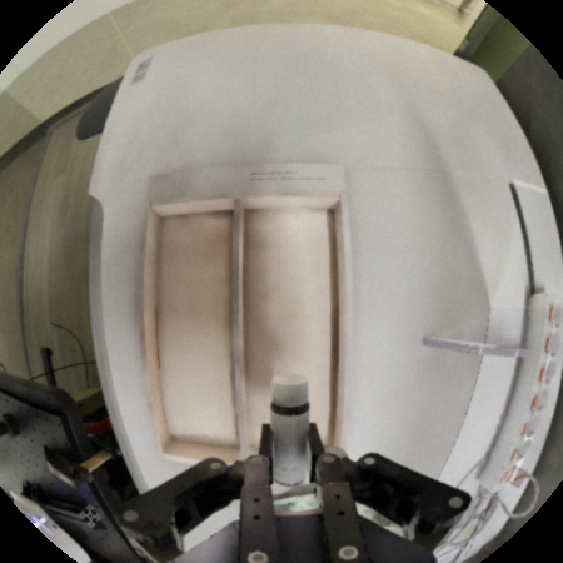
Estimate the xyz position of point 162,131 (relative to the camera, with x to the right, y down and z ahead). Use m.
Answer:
(-0.144, -0.180, 0.224)

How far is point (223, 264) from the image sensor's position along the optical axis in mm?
211

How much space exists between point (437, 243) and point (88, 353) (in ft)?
4.595

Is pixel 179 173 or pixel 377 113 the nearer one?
pixel 179 173

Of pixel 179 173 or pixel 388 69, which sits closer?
pixel 179 173

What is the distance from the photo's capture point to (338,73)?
233 millimetres

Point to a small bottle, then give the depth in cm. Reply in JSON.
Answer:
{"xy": [297, 418], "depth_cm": 11.8}

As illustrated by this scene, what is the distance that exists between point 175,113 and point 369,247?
279 mm

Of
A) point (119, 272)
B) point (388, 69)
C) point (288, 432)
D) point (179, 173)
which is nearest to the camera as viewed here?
point (288, 432)

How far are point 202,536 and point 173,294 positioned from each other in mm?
352

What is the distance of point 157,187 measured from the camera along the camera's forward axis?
0.620 ft

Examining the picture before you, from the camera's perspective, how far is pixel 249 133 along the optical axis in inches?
8.78

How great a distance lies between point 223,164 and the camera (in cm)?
22.0

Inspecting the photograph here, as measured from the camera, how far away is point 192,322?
0.207 meters

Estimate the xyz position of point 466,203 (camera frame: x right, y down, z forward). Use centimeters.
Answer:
(22.6, -9.5, 22.0)

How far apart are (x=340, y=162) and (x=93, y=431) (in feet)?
1.757

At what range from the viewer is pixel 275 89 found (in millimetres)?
229

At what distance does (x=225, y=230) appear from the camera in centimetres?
21.3
